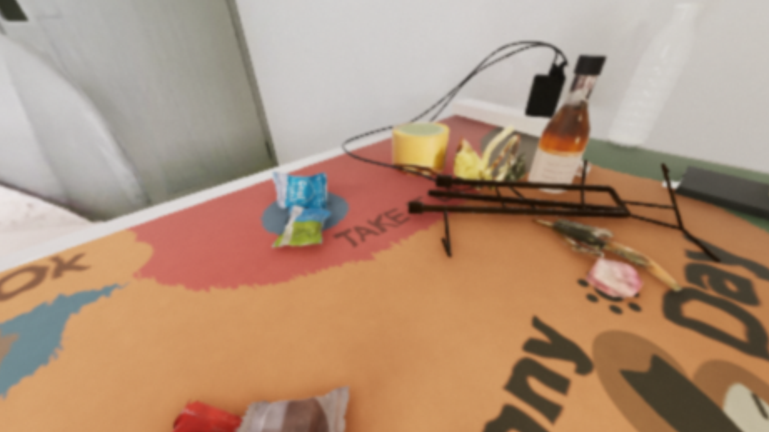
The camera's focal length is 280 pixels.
Question: Exceeds 0.2 meters in width: the yellow tape roll? Return a boolean.
Answer: False

Question: Depth reading at the glass bottle at pixel (574, 129)?
Answer: 0.298 meters

Question: Estimate depth: the translucent white bottle at pixel (633, 120).
Answer: 0.443 meters

Question: Estimate the real-world distance between the yellow tape roll at pixel (422, 137) and the dark grey slab at pixel (731, 194).
Answer: 0.353 meters

